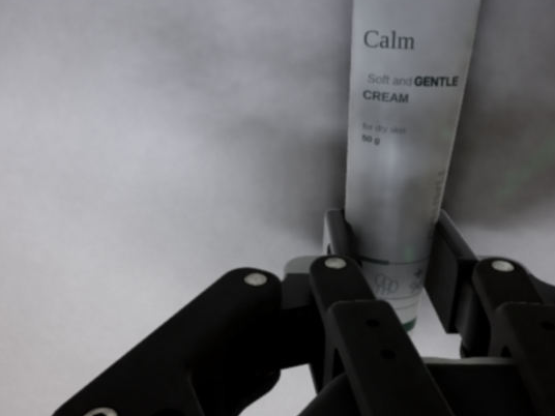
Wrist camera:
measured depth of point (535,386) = 8 centimeters
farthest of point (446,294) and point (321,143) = Point (321,143)
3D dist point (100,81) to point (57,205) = 4 centimeters
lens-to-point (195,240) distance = 18 centimeters
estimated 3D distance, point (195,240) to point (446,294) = 8 centimeters
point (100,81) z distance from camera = 16 centimeters
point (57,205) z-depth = 18 centimeters
